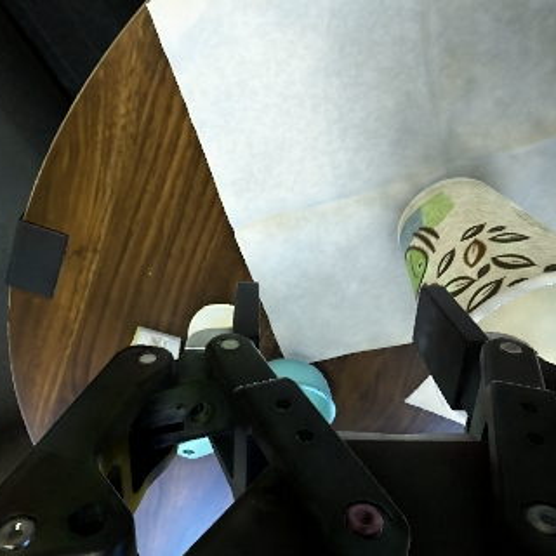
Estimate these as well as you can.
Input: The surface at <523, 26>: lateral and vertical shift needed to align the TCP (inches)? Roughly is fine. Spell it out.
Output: right by four inches and up by three inches
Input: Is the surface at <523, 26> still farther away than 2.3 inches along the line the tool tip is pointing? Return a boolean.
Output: true
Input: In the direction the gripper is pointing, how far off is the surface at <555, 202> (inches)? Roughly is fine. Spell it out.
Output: five inches
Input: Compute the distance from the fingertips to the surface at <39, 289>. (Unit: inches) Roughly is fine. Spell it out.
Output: eight inches
